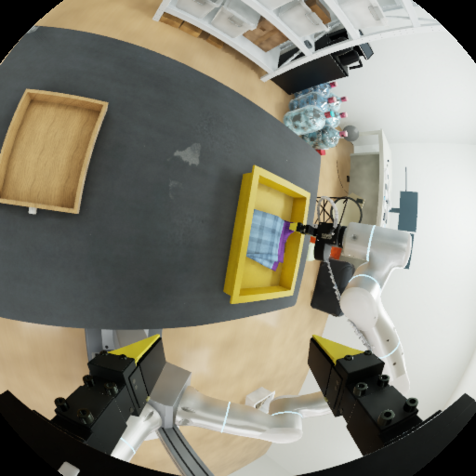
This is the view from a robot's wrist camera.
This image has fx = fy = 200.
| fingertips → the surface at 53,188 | 0.442 metres. |
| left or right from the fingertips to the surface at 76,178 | Left. |
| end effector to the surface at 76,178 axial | 0.207 metres. |
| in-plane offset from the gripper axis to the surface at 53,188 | Left 0.370 metres, up 0.165 metres. |
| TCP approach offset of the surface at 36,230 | 0.164 metres. |
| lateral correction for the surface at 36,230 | Left. |
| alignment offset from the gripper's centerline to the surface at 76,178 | Left 0.328 metres, up 0.187 metres. |
